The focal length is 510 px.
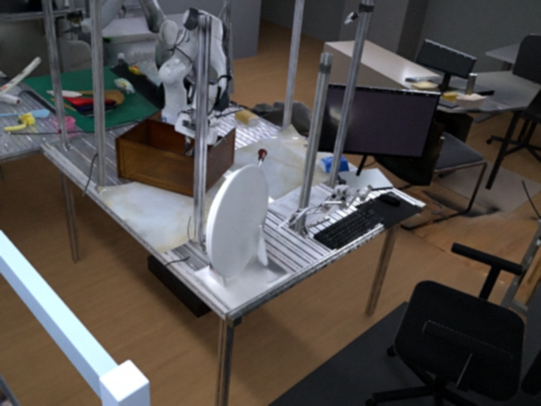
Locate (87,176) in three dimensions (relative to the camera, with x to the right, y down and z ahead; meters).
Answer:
(-0.838, -0.122, 2.322)

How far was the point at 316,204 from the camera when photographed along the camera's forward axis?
2.310m

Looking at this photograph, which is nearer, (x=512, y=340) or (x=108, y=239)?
(x=512, y=340)

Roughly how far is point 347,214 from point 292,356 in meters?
0.781

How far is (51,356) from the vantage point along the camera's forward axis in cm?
236.5

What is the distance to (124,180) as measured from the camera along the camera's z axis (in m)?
2.324

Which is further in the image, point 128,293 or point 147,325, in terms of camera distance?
point 128,293

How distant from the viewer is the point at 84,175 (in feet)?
7.625

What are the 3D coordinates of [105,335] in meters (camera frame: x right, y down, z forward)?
(-0.815, 0.652, 2.501)

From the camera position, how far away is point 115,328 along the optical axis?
2.543m

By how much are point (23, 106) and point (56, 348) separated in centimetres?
144.8

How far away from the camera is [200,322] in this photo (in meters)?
2.632

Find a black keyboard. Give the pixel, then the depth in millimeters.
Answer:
(342,227), 2137 millimeters

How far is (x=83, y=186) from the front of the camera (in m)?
2.272

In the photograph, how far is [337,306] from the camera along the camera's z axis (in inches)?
111.52

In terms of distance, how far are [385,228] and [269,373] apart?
88.1 cm

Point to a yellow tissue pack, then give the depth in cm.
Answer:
(242,116), 293.4 cm

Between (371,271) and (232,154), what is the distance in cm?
120.9

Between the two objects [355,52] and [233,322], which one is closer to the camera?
[233,322]
